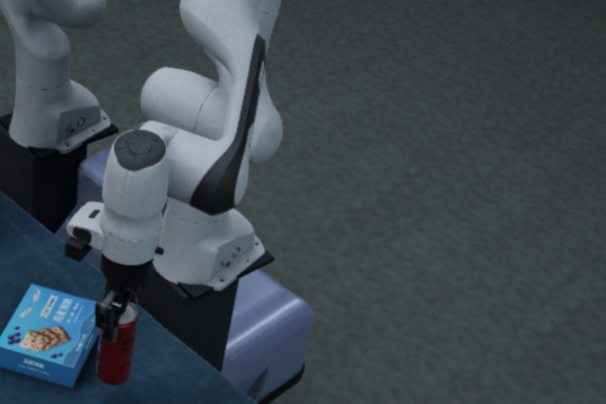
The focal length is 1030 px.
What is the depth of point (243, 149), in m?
1.428
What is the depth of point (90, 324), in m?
1.753
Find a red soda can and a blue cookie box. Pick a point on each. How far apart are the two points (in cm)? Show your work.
Red soda can: pixel (115, 354), depth ≈ 159.6 cm
Blue cookie box: pixel (55, 328), depth ≈ 173.8 cm
Gap across the image ≈ 11.3 cm
Depth gap = 173.8 − 159.6 = 14.2 cm
Distance = √(gap across the image² + depth gap²) = √(11.3² + 14.2²) = 18.1 cm
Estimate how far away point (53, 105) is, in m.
2.136
